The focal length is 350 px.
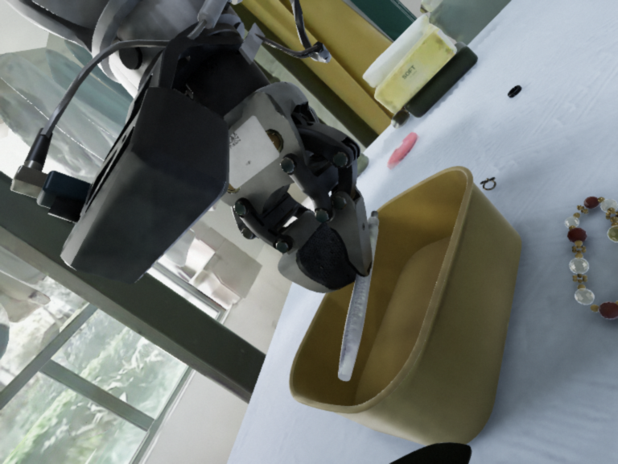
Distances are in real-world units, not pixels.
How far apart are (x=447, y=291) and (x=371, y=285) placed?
12.3 cm

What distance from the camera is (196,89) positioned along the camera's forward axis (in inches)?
7.10

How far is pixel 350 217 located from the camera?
0.20 m

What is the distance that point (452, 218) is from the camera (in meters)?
0.27

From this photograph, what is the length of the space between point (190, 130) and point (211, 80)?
0.306 feet

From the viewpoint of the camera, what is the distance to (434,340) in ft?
0.52

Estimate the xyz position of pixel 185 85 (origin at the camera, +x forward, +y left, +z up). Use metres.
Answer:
(0.185, 0.064, 0.076)

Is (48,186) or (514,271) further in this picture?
(514,271)

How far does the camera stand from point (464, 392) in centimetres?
16.3

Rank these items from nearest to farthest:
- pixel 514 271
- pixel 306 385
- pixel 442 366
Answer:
pixel 442 366 → pixel 514 271 → pixel 306 385

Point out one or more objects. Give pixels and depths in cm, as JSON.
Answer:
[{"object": "yellow tissue box", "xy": [397, 84], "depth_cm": 54.7}, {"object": "pink oval disc", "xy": [414, 138], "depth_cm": 51.2}, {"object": "pen", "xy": [356, 324], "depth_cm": 19.0}]

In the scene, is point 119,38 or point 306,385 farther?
point 306,385

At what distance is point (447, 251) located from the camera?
0.18 meters

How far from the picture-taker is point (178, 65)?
0.17 metres

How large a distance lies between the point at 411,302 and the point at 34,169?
0.24 m

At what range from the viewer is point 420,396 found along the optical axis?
156mm

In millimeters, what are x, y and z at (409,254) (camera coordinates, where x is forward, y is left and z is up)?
(310, -88, -20)

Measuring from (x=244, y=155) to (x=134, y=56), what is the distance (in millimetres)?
69
